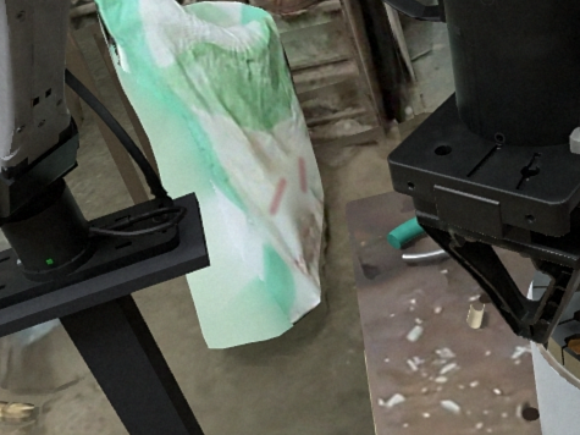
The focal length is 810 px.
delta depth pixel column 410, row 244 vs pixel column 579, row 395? ~9.2 inches
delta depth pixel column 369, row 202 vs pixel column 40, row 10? ~8.4 inches
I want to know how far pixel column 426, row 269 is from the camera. ~22.2 inches
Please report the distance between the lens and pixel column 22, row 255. ~24.8 inches
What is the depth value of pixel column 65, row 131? ~22.1 inches
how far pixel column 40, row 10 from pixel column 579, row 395 ~13.0 inches
